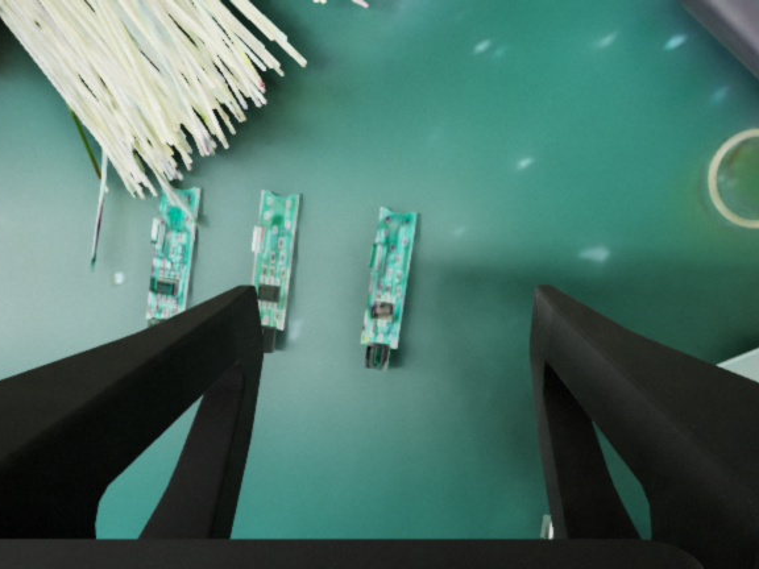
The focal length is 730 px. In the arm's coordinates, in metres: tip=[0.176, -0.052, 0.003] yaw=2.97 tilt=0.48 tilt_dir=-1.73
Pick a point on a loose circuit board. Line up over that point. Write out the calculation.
Loose circuit board: at (377, 327)
Where the gripper would land: (403, 294)
Offset right in the picture: about -0.006 m
Offset up in the picture: about -0.007 m
Picture right, in the arm's axes = (cos(yaw), sin(yaw)) = (cos(2.97), sin(2.97)) = (-0.985, 0.171)
Picture up, in the arm's axes = (-sin(yaw), cos(yaw)) = (-0.171, -0.985)
Move = offset right * picture right + offset up * picture up = -0.006 * (-0.985, 0.171) + (-0.007) * (-0.171, -0.985) = (0.007, 0.006) m
New position = tip + move = (0.176, -0.052) + (0.007, 0.006) = (0.183, -0.046) m
Distance to move = sqrt(0.007^2 + 0.006^2) = 0.009 m
Lined up to begin with (within 0.02 m)? 0.009 < 0.02, so yes
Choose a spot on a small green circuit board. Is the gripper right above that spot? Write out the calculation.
Small green circuit board: at (266, 285)
Where the gripper would land: (403, 294)
Offset right in the picture: about -0.031 m
Offset up in the picture: about 0.002 m
Picture right, in the arm's axes = (cos(yaw), sin(yaw)) = (cos(2.97), sin(2.97)) = (-0.985, 0.171)
Picture up, in the arm's axes = (-sin(yaw), cos(yaw)) = (-0.171, -0.985)
Move = offset right * picture right + offset up * picture up = -0.031 * (-0.985, 0.171) + 0.002 * (-0.171, -0.985) = (0.030, -0.007) m
New position = tip + move = (0.176, -0.052) + (0.030, -0.007) = (0.206, -0.059) m
Distance to move = sqrt(0.030^2 + (-0.007)^2) = 0.031 m
Lined up (within 0.02 m)? 0.031 >= 0.02, so no
